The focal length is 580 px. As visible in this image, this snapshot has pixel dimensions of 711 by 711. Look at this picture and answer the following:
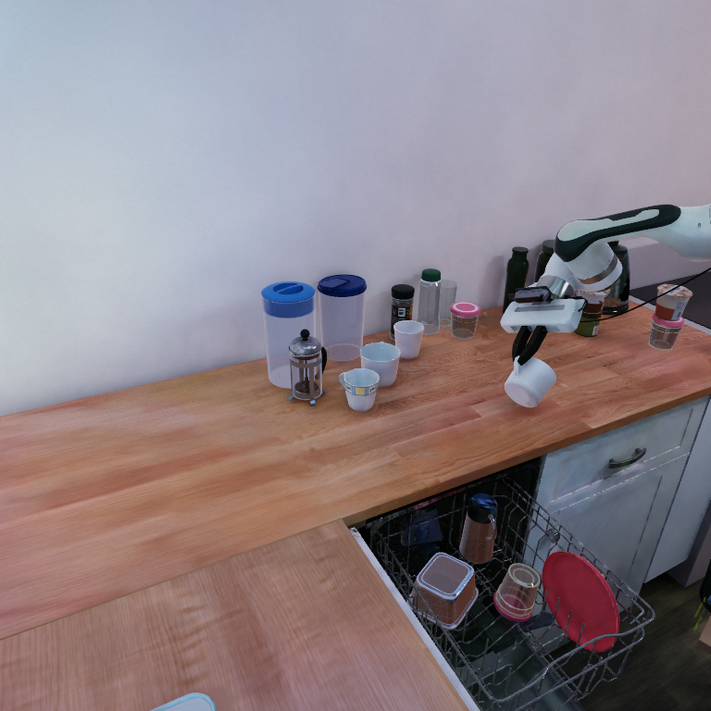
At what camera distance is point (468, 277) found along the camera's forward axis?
1812 mm

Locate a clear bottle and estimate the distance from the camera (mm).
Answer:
[425, 296], 1680 mm

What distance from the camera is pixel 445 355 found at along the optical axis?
1.622m

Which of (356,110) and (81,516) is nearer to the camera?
(81,516)

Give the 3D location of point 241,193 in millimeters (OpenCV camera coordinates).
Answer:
(-271, -383, 1375)

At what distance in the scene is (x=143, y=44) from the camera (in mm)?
1158

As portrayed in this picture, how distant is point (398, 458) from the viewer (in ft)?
4.006

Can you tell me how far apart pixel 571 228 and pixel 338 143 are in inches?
23.35

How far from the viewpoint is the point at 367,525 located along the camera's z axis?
3.740ft

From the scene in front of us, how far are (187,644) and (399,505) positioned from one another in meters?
0.455

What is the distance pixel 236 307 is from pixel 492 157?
2.769ft

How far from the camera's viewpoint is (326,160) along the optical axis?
1436mm

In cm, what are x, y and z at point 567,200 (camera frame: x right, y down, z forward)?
(68.2, -49.8, 186.2)

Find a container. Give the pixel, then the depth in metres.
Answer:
(337, 295), 1.483 metres

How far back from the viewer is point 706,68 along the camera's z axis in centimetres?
188.9

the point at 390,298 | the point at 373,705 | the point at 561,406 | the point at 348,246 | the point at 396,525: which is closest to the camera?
the point at 373,705

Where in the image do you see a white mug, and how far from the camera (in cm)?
(376, 362), 142.1 cm

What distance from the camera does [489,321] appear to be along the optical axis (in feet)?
5.982

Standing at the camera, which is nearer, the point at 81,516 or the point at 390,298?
the point at 81,516

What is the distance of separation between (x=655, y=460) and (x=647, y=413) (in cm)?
25.2

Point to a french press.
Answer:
[301, 366]
